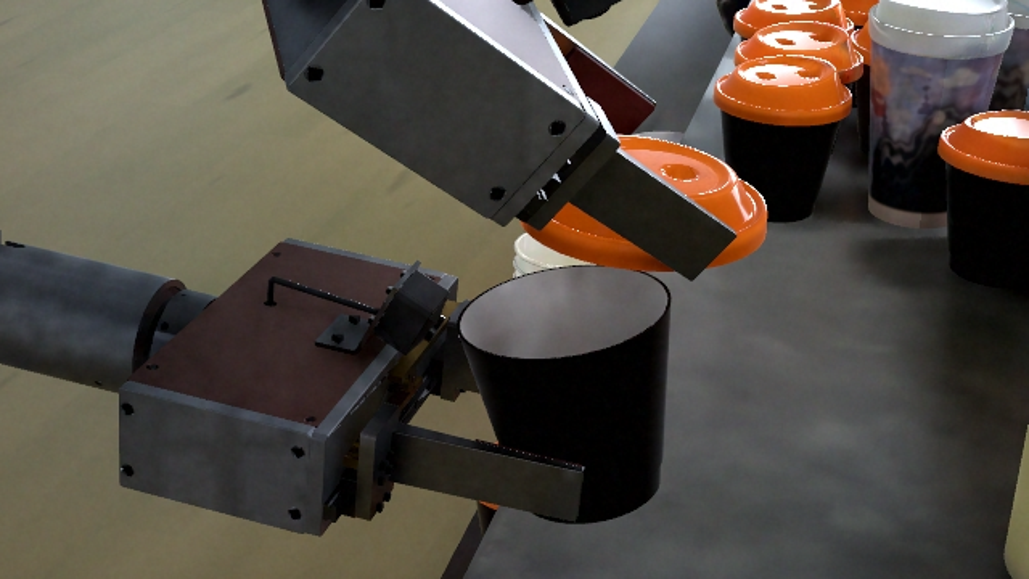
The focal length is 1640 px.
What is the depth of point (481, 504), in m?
1.245
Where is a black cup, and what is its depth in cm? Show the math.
Position in the image: (576, 388)
Endpoints: (479, 389), (665, 398)
Span in the image = sqrt((665 - 479)^2 + (398 - 389)^2) = 186 px
Actual span ≈ 7.0 cm
Distance from the camera = focal length * actual span / span in the image = 1640 * 7.0 / 186 = 61.7 cm
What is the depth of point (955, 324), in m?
0.951
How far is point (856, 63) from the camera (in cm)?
113.7
